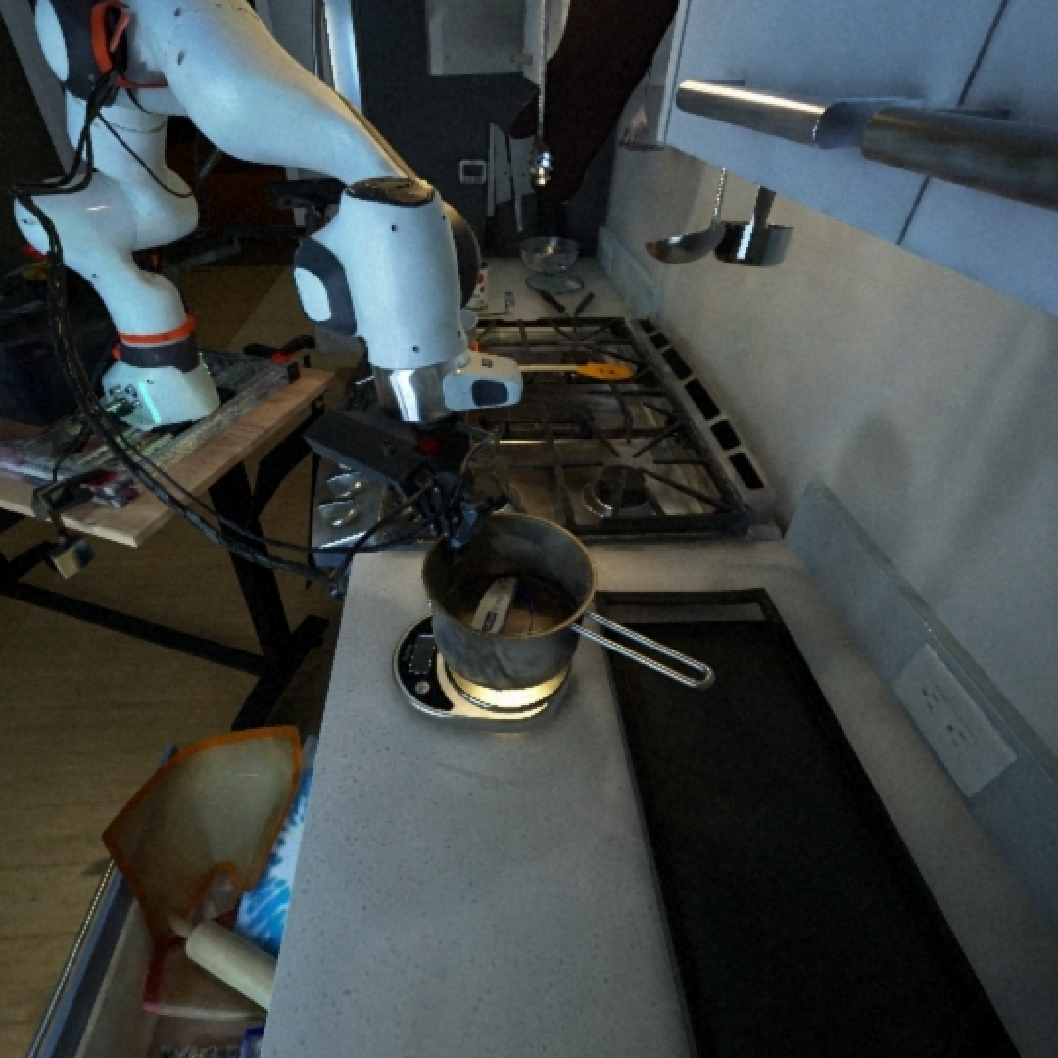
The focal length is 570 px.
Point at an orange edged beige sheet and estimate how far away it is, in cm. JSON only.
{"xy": [173, 866], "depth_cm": 107.1}
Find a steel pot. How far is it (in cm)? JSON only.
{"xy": [561, 616], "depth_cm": 64.8}
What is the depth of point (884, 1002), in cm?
42.1
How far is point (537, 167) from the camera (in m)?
1.202
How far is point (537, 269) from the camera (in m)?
1.796
